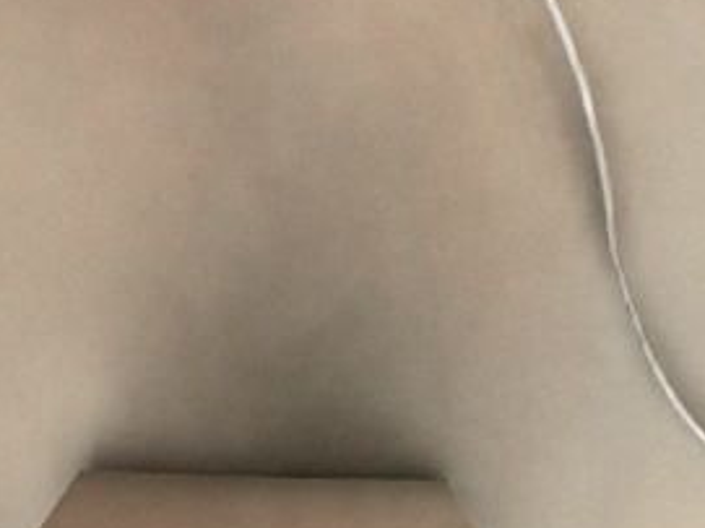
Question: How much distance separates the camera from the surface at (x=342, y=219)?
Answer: Maybe 166 mm.

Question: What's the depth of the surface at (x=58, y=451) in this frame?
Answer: Approximately 163 mm.

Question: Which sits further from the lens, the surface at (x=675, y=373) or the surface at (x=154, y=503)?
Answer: The farther one is the surface at (x=675, y=373).

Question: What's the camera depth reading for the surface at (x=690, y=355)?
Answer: 181 mm from the camera.

